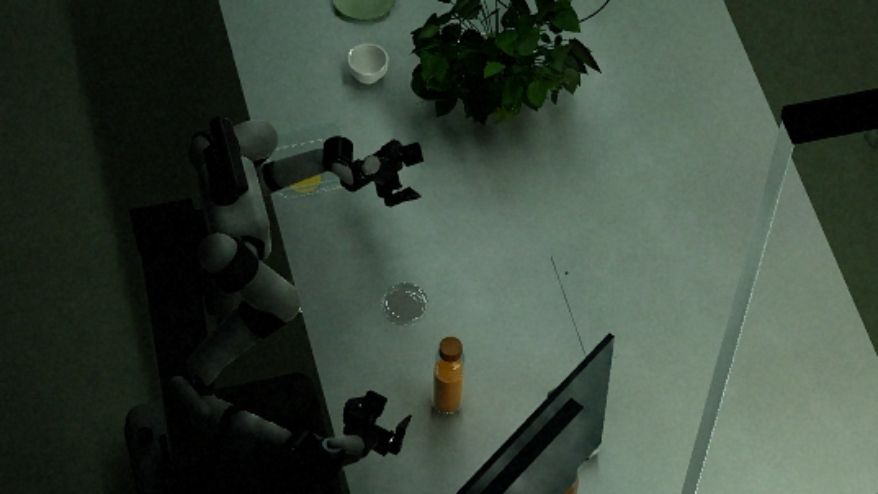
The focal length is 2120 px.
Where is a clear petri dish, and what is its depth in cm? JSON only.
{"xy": [409, 308], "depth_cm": 467.9}
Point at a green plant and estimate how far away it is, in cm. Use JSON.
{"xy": [481, 58], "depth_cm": 476.1}
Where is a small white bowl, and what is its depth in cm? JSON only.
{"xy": [368, 62], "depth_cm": 506.1}
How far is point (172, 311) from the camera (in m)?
4.417
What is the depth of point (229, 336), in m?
4.245
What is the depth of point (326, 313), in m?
4.691
